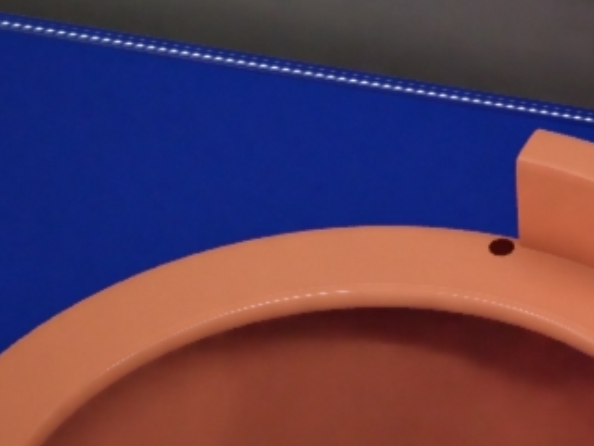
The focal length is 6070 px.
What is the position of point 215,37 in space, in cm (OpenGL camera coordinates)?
(-0.8, 1.8, -60.2)

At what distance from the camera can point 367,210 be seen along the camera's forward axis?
1.880ft

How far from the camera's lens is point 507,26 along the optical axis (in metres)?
0.588

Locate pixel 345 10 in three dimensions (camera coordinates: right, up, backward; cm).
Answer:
(0.5, 2.1, -59.4)

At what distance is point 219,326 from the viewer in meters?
0.493

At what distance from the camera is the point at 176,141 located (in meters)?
0.582

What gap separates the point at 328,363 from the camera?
508 mm

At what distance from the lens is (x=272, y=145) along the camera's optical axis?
581mm

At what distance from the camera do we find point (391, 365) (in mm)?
508

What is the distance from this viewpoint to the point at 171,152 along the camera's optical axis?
22.87 inches

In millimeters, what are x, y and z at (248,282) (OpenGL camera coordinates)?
(-4, -5, -495)

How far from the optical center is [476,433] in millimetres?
512
